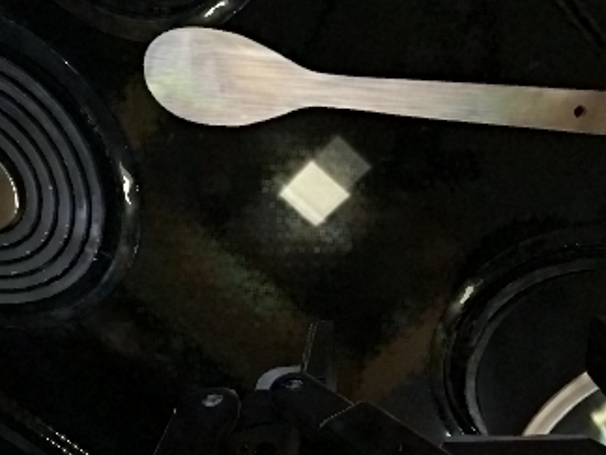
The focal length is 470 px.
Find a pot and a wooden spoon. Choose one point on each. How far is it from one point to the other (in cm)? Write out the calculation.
Pot: pixel (509, 401), depth: about 27.3 cm
Wooden spoon: pixel (244, 90), depth: about 30.4 cm
Offset across the image: about 25.5 cm
Depth offset = 30.4 - 27.3 = 3.1 cm
Distance = sqrt(offset across the image^2 + depth offset^2) = sqrt(25.5^2 + 3.1^2) = 25.7 cm
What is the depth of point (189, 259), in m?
0.357
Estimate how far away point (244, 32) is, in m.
0.299
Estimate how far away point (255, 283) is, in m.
0.361
